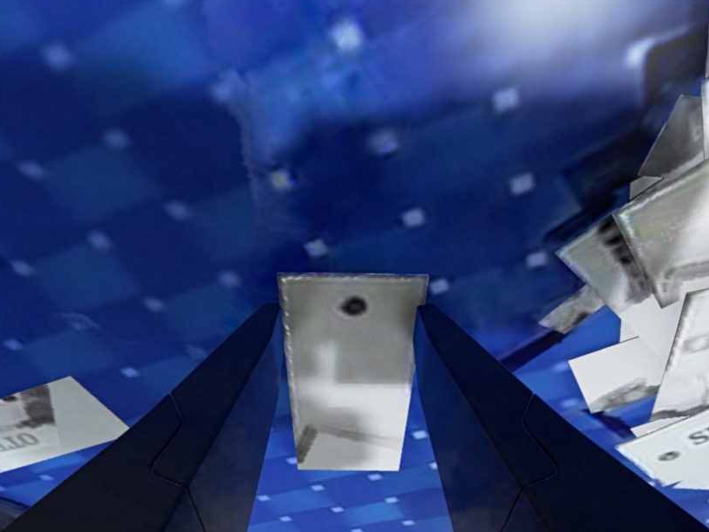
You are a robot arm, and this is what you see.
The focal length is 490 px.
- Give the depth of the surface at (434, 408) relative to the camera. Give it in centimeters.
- Approx. 9.3 centimeters.
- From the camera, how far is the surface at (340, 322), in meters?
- Approx. 0.109 meters.
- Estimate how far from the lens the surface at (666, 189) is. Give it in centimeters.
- Approx. 9.4 centimeters.
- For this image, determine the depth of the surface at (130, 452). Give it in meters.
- Approx. 0.062 meters.
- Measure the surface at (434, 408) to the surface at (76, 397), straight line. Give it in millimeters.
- Approx. 121 millimeters.
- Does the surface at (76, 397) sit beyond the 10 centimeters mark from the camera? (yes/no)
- Yes.
